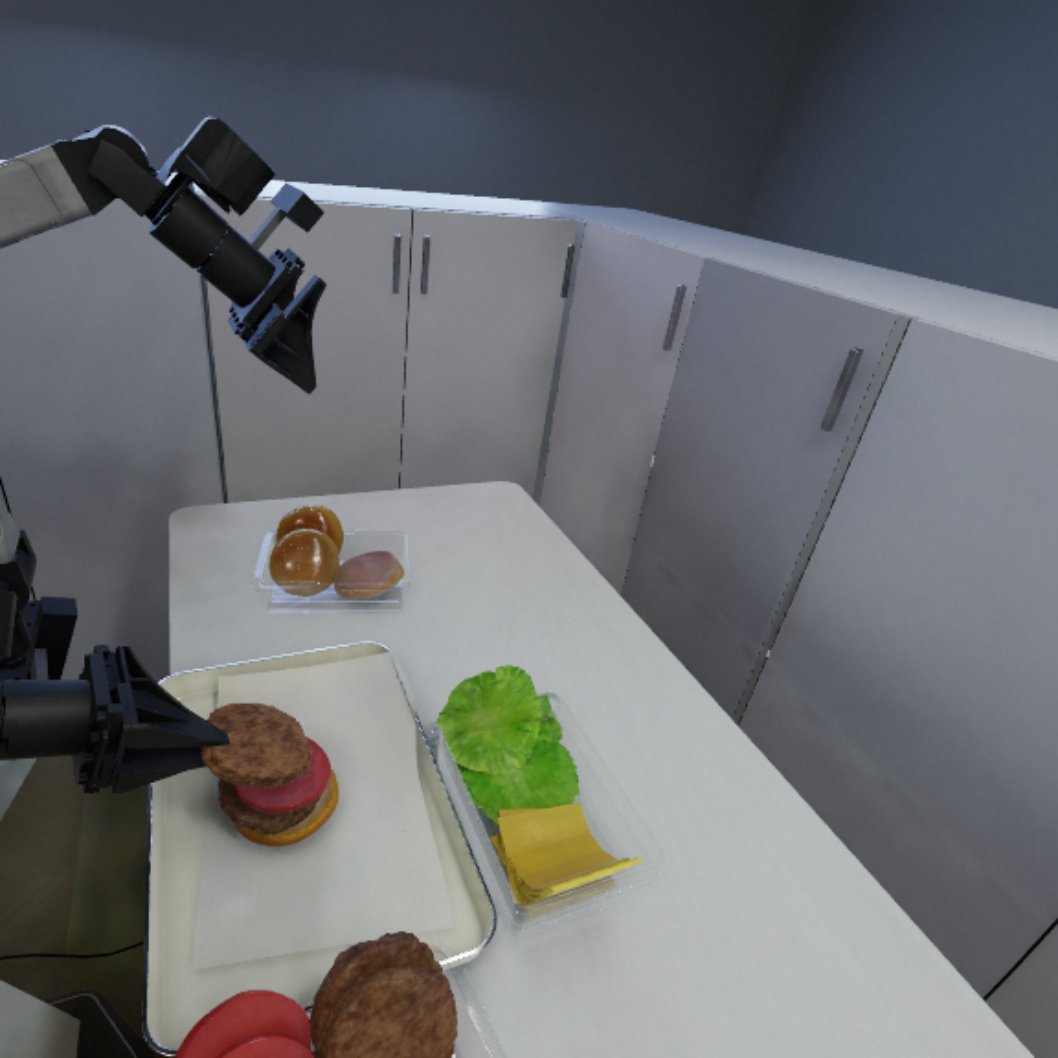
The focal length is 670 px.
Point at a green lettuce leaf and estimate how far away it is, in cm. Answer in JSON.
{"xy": [478, 700], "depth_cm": 63.5}
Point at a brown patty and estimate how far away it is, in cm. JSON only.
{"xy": [261, 759], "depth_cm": 54.7}
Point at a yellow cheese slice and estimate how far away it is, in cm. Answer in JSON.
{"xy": [535, 832], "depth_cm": 58.1}
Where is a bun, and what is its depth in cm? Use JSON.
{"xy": [305, 831], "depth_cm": 57.9}
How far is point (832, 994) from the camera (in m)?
0.528
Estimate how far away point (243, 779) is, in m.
0.532
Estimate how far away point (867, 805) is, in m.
0.906
